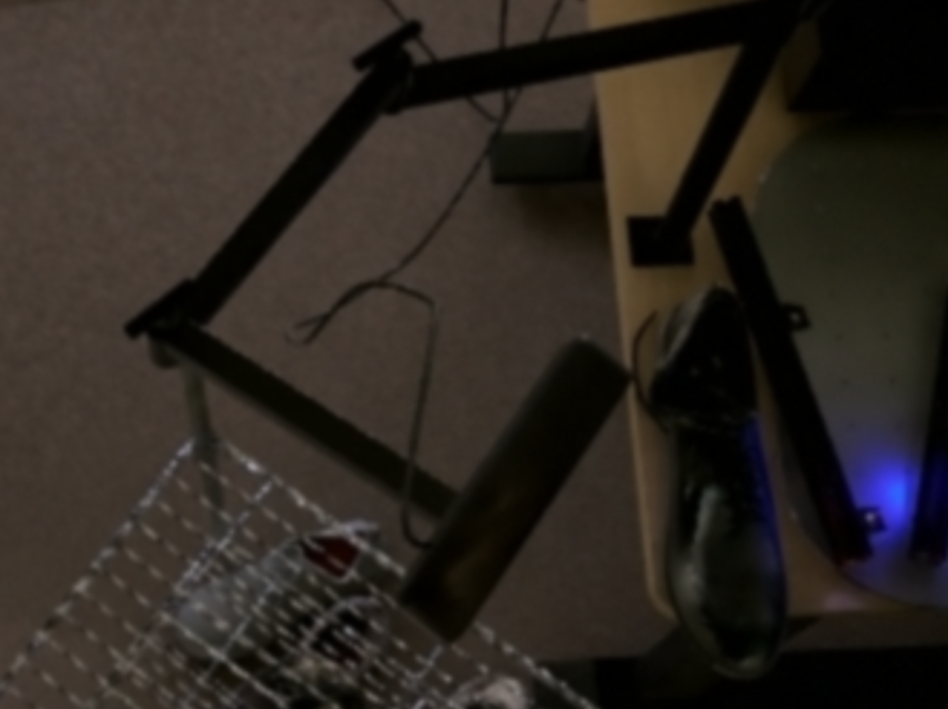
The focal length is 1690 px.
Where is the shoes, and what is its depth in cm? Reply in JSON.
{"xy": [710, 514], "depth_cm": 132.2}
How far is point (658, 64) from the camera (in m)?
1.529
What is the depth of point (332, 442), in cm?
97.3
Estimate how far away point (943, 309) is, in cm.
144.9
